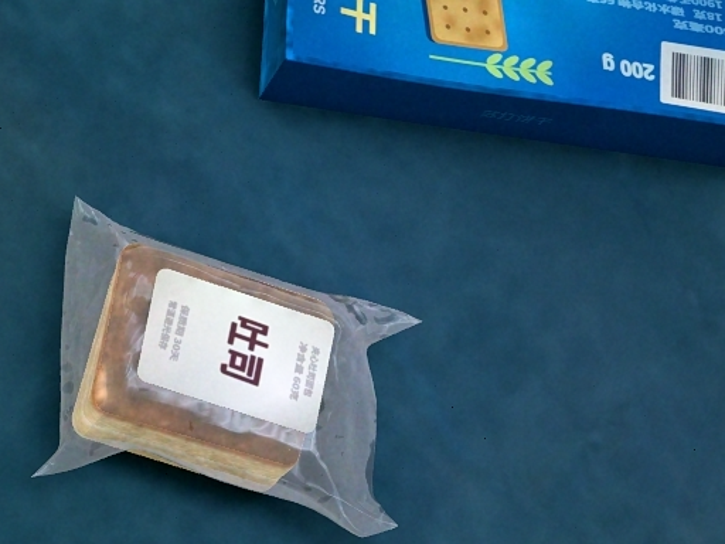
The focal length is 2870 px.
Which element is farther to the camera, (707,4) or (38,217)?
(707,4)

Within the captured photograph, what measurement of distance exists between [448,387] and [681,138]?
15.1 cm

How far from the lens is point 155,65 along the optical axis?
1.182 m

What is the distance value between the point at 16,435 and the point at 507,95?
0.245 m

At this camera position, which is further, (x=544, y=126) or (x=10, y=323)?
(x=544, y=126)

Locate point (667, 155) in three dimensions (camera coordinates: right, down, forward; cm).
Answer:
(13.2, -5.0, 123.8)

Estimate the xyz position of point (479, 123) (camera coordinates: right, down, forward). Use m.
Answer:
(0.049, -0.062, 1.208)

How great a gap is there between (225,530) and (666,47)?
0.913 ft

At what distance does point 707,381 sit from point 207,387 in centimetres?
23.9

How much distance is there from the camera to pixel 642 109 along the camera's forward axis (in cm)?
119.5

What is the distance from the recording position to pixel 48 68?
1.167 metres

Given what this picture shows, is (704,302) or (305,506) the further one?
(704,302)

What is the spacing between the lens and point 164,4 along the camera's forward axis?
3.910ft

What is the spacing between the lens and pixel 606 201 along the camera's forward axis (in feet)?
4.029

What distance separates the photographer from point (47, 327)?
3.716ft

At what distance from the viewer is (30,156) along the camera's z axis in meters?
1.153

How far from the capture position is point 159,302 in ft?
3.605
